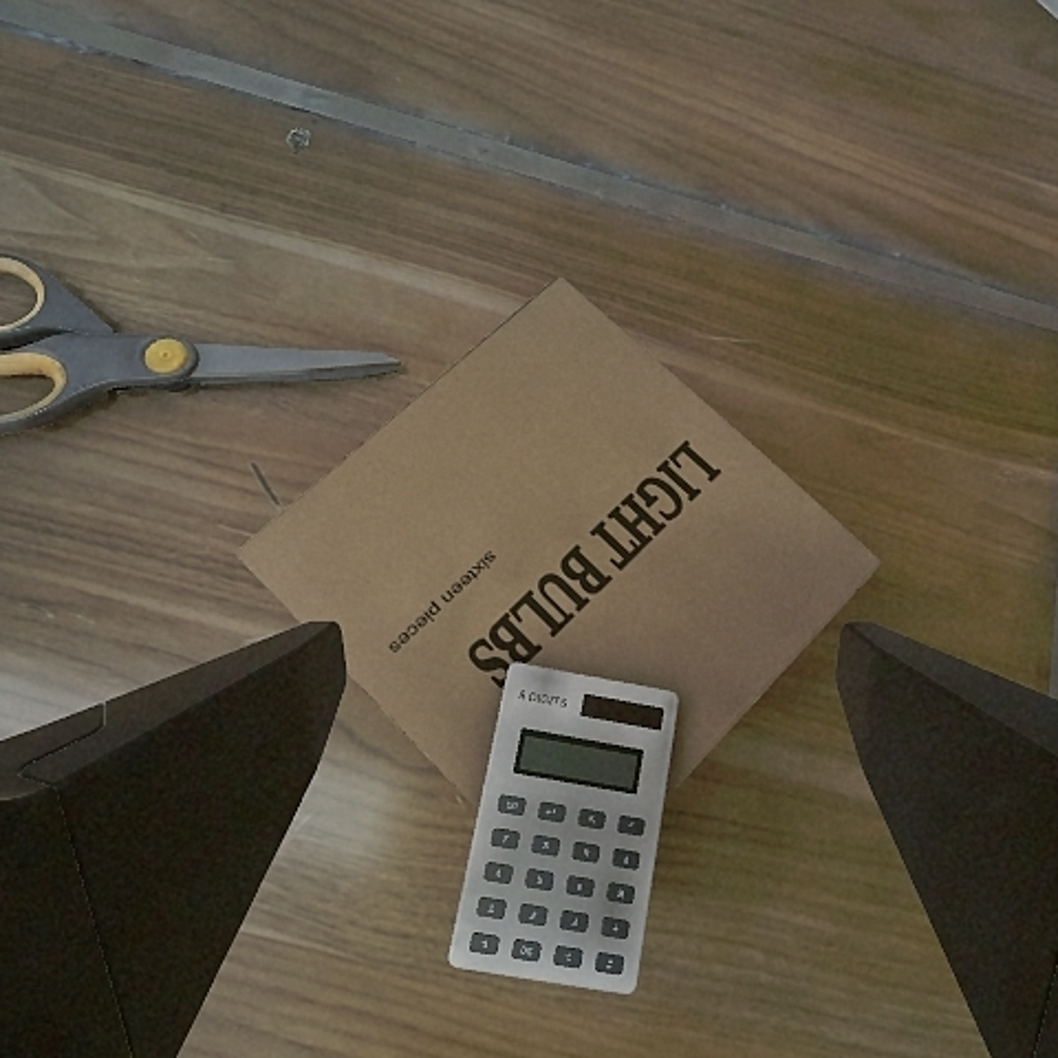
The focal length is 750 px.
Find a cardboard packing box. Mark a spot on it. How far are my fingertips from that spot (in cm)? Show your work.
Where the fingertips would meet: pixel (591, 657), depth: about 11.3 cm
Cardboard packing box: pixel (646, 508), depth: about 25.7 cm
Forward = object depth - fingertip depth = 25.7 - 11.3 = 14.4 cm
Right of the fingertips: about 1.6 cm
Down from the fingertips: about -2.6 cm
Straight-line distance = sqrt(forward^2 + right^2 + down^2) = sqrt(14.4^2 + 1.6^2 + (-2.6)^2) = 14.7 cm
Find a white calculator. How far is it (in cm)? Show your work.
Location: (580, 882)
Edges: (478, 813), (656, 843)
Apparent span = sqrt((656 - 478)^2 + (843 - 813)^2) = 181 px
True span: about 5.4 cm
Distance = focal length * true span / apparent span = 750 * 5.4 / 181 = 22.4 cm
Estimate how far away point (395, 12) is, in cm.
39.7
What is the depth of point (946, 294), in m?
0.40
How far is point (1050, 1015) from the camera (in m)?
0.07
